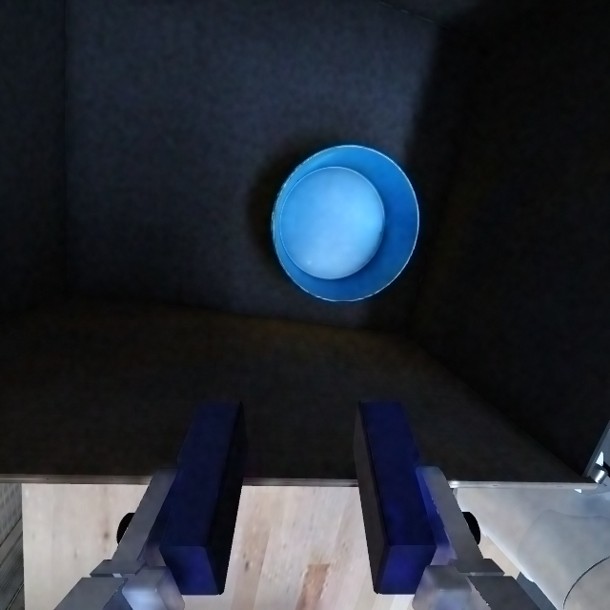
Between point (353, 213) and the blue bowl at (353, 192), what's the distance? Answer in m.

0.018 m.

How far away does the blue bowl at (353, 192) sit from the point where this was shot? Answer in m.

0.282 m.

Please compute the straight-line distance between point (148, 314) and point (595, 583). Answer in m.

0.485 m.

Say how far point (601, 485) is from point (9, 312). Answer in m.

0.643 m.

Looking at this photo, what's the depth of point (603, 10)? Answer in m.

0.188 m.

